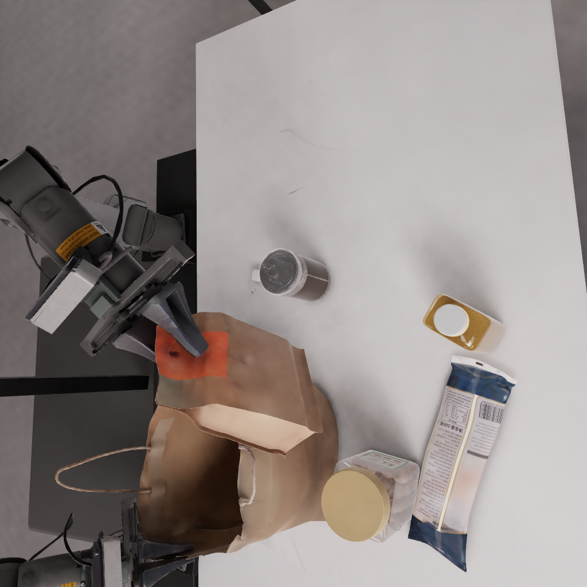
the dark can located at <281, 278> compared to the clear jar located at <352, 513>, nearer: the clear jar
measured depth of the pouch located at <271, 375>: 54.9 centimetres
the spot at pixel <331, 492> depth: 72.4 centimetres
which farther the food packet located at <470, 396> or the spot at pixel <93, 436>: the spot at pixel <93, 436>
